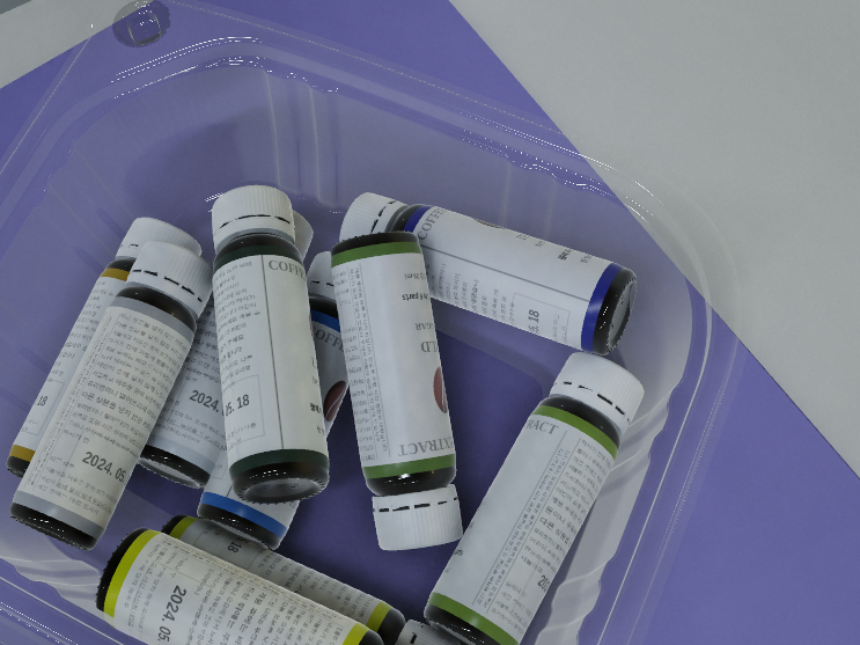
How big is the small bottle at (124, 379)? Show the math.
Actual span ~ 6.4 cm
Opposite edges: (48, 535), (167, 295)
Apparent span = sqrt((167 - 48)**2 + (535 - 295)**2) = 268 px
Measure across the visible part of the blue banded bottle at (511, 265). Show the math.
Actual span ~ 2.3 cm
Opposite edges: (494, 319), (522, 234)
Apparent span = sqrt((522 - 494)**2 + (319 - 234)**2) = 89 px
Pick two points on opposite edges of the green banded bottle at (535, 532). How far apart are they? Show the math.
Actual span ~ 2.3 cm
Opposite edges: (481, 502), (568, 550)
Apparent span = sqrt((568 - 481)**2 + (550 - 502)**2) = 99 px
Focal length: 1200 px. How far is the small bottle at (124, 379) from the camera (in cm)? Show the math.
Distance = focal length * actual span / apparent span = 1200 * 6.4 / 268 = 28.7 cm
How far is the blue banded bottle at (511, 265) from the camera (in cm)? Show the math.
Distance = focal length * actual span / apparent span = 1200 * 2.3 / 89 = 31.0 cm
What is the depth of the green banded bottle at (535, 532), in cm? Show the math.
Distance = focal length * actual span / apparent span = 1200 * 2.3 / 99 = 27.9 cm
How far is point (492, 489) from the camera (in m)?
0.30
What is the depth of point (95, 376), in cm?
29.5
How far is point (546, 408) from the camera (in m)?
0.30
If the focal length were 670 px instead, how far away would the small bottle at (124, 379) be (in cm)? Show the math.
Distance = focal length * actual span / apparent span = 670 * 6.4 / 268 = 16.0 cm
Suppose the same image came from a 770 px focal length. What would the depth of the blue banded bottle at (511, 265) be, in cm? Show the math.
Distance = focal length * actual span / apparent span = 770 * 2.3 / 89 = 19.9 cm
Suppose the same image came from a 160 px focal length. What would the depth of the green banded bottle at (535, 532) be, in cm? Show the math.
Distance = focal length * actual span / apparent span = 160 * 2.3 / 99 = 3.7 cm
